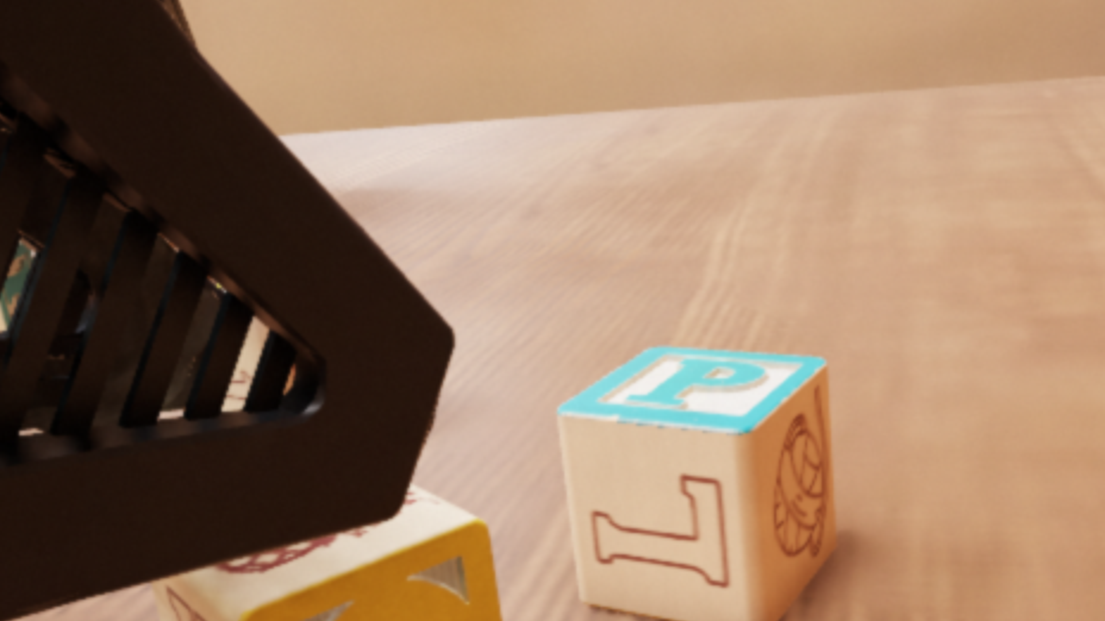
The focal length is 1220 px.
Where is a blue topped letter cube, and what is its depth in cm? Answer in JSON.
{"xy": [682, 503], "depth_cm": 16.2}
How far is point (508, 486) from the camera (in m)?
0.221
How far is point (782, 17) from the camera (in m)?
0.752
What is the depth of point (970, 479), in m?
0.205
